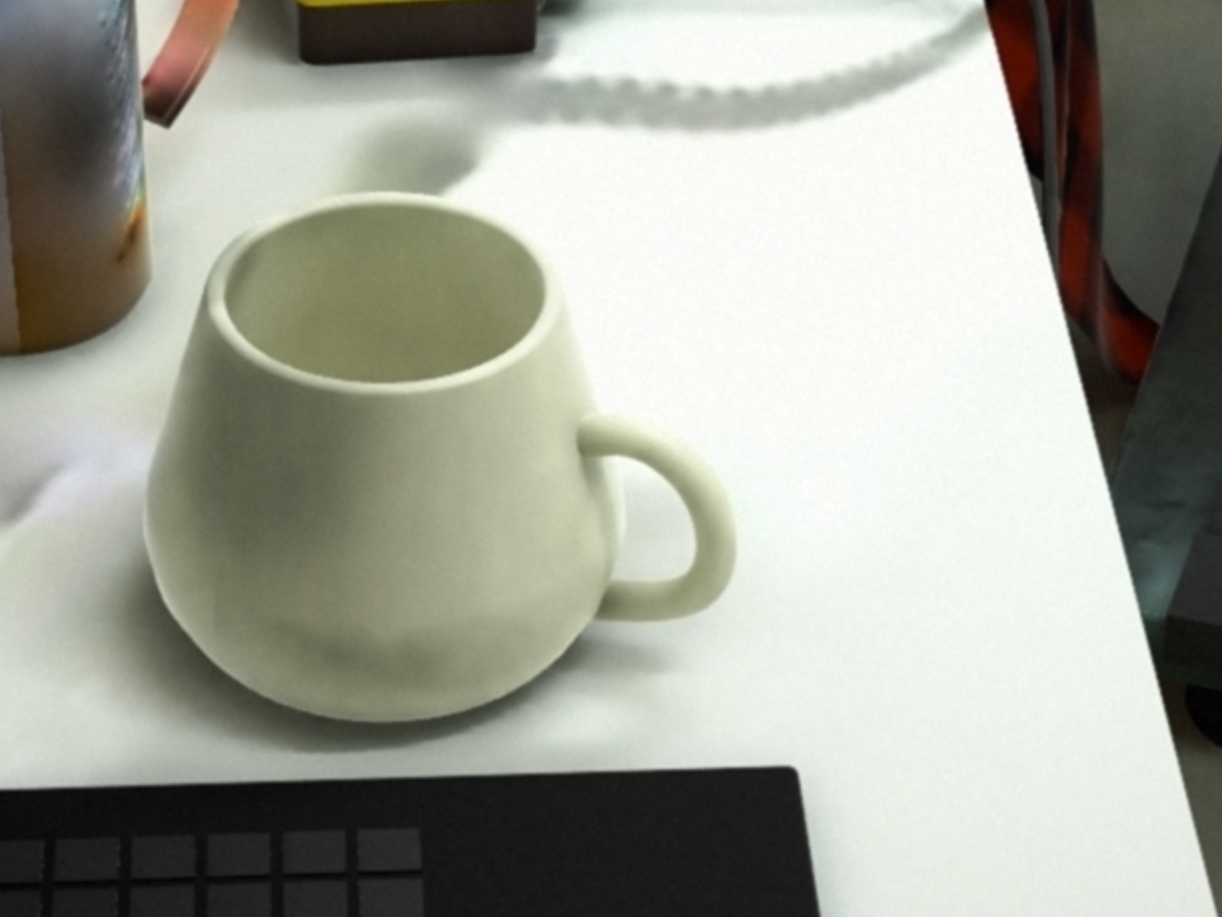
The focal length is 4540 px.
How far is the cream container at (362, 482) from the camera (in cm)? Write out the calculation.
Physical size: about 13.6 cm
Opposite edges: (302, 204), (507, 693)
Size in the image = sqrt((507 - 302)^2 + (693 - 204)^2) = 530 px
Distance = focal length * physical size / size in the image = 4540 * 13.6 / 530 = 116.5 cm
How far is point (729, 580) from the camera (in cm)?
115.5
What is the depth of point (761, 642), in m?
1.187
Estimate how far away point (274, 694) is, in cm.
114.3
